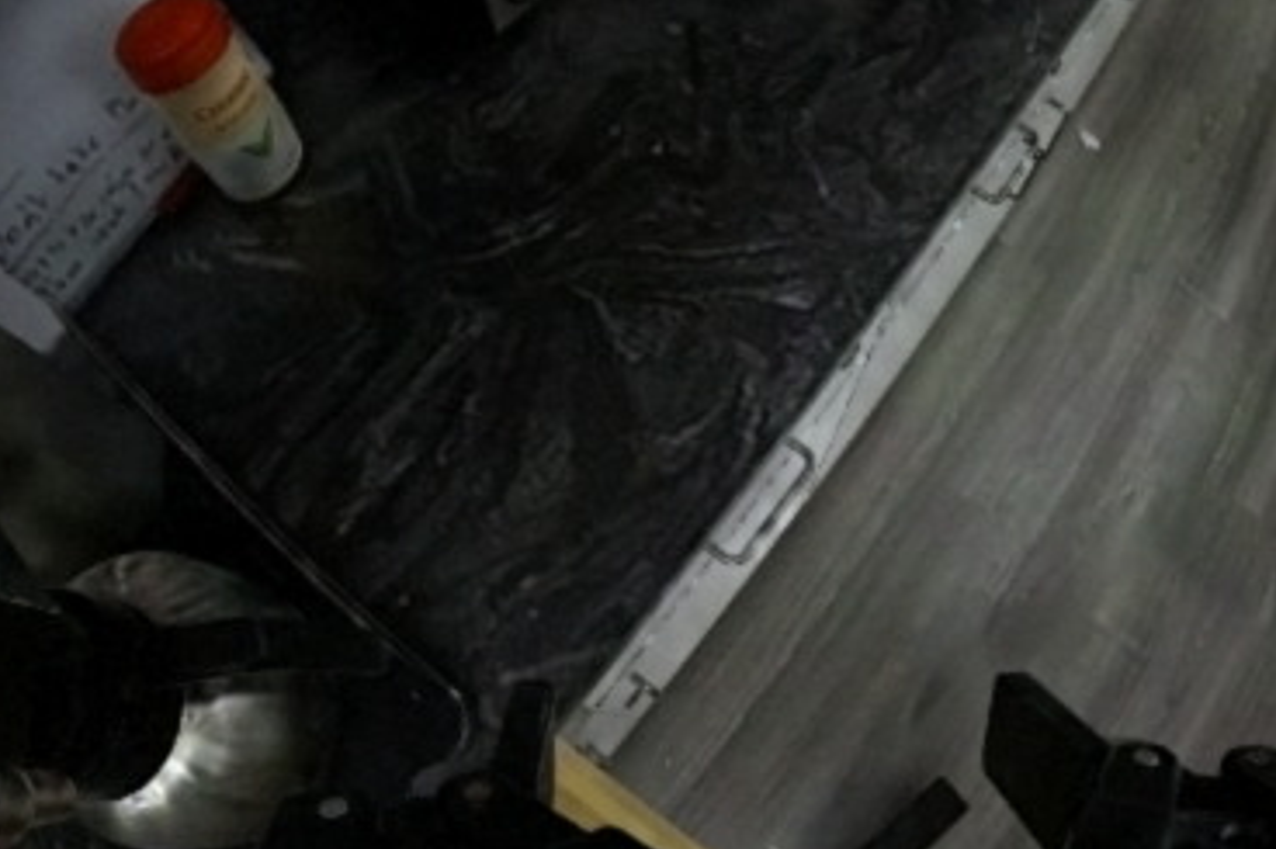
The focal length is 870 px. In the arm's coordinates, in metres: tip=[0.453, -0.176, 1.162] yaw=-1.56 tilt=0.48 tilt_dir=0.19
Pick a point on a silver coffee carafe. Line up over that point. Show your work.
Silver coffee carafe: pixel (175, 767)
Spot straight below the gripper: (702, 725)
Offset right in the image ~ -0.254 m
Offset up in the image ~ -0.034 m
Image right, in the arm's axes = (cos(yaw), sin(yaw)) = (cos(-1.56), sin(-1.56)) = (0.011, -1.000)
Image up, in the arm's axes = (-sin(yaw), cos(yaw)) = (1.000, 0.011)
Move = offset right * image right + offset up * image up = -0.254 * (0.011, -1.000) + (-0.034) * (1.000, 0.011) = (-0.037, 0.254) m
Goal = tip + move = (0.453, -0.176) + (-0.037, 0.254) = (0.416, 0.078) m
Distance to move = sqrt((-0.037)**2 + 0.254**2) = 0.257 m
Already lined up (within 0.02 m)? 0.257 >= 0.02, so no
